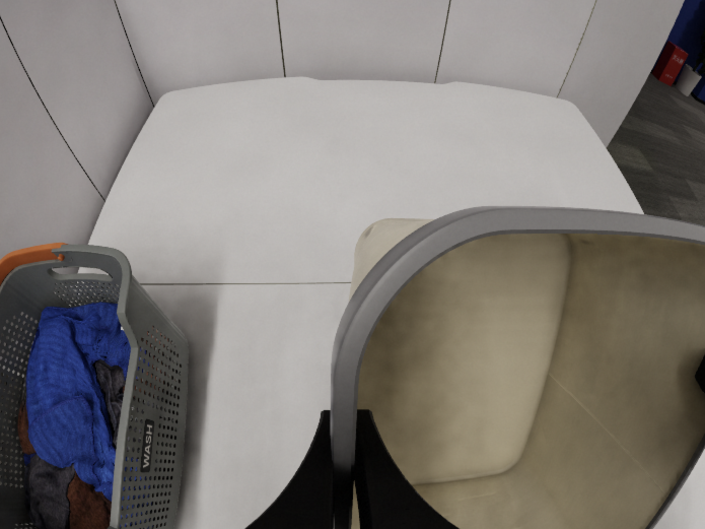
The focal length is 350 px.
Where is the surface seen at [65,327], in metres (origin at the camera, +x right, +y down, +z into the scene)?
(-0.382, 0.083, 0.347)

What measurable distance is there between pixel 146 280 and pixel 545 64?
110.0cm

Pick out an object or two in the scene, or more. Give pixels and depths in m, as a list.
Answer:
- dark grey towel (44, 507): 0.236 m
- brown towel (21, 415): 0.288 m
- grey perforated basket (27, 274): 0.318 m
- blue towel (52, 401): 0.303 m

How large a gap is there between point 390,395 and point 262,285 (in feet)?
0.849

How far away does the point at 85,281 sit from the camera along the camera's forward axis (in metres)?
0.354

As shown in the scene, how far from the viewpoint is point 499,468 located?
36.8cm

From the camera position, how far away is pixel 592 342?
0.263 meters

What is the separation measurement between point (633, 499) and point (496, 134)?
72.8 centimetres

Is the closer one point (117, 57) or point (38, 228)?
point (38, 228)

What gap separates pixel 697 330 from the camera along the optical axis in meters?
0.150

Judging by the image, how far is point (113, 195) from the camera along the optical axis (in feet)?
1.932

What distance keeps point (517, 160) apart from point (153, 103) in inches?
39.13

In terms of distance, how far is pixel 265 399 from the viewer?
41.5 cm

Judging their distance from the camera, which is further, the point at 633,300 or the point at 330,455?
the point at 633,300

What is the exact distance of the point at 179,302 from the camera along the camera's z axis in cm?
47.9

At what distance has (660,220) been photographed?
0.298 feet

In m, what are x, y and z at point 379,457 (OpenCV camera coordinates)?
(0.009, 0.062, 0.100)

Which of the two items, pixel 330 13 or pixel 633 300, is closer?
pixel 633 300
